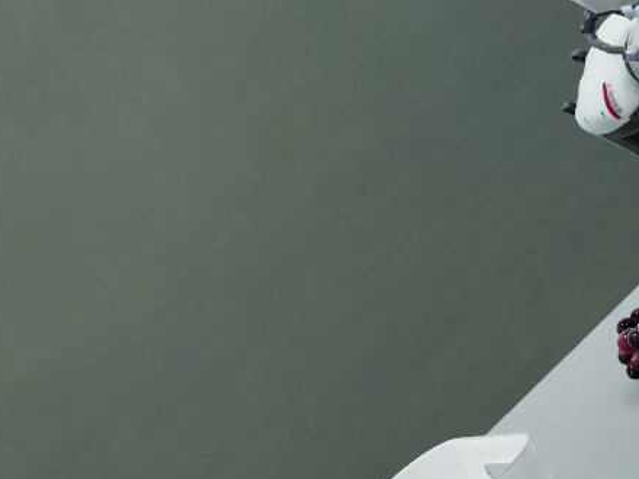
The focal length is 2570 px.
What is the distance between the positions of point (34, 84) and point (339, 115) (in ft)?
1.040

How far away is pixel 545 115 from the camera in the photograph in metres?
2.631

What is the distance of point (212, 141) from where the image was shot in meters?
2.444

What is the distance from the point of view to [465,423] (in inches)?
98.55

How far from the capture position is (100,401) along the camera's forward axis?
2.330 m

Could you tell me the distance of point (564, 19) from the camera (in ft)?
8.758

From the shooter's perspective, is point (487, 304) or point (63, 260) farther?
point (487, 304)

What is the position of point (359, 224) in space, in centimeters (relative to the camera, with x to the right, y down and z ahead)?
(3.9, -1.5, 249.8)

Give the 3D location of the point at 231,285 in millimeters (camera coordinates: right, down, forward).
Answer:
(-82, 43, 2419)

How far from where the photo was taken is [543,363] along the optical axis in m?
2.561

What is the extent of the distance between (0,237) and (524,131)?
0.586 meters

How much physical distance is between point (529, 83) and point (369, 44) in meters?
0.186

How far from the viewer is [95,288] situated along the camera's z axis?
2.353 metres

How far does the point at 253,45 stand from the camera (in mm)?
2489

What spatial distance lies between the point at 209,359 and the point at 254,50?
0.313 meters

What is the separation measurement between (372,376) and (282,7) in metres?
0.371

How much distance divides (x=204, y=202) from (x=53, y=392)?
244 mm

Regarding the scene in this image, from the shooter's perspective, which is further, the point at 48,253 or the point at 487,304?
the point at 487,304

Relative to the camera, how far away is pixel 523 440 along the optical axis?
1.832m

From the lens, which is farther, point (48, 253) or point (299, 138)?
point (299, 138)

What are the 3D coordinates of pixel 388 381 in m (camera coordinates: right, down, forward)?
(0.066, 0.136, 2.474)
